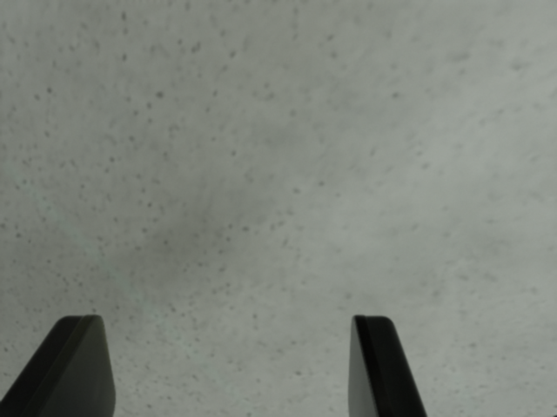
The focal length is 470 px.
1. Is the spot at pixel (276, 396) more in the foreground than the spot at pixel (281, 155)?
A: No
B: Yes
A
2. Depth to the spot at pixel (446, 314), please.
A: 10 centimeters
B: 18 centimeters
B
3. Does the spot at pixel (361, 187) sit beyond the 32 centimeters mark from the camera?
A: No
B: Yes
A
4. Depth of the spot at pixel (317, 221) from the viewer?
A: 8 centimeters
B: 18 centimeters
B
